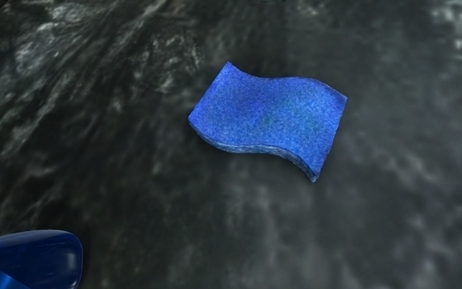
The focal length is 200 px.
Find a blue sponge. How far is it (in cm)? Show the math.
Pixel: (228, 121)
Opposite edges: (205, 92), (333, 137)
Size in pixels = sqrt((333 - 205)**2 + (137 - 92)**2) = 136 px
True size ~ 10.5 cm
Depth = focal length * true size / size in pixels = 200 * 10.5 / 136 = 15.4 cm
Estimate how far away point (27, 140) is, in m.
0.207
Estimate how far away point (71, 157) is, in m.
0.192
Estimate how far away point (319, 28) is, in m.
0.209
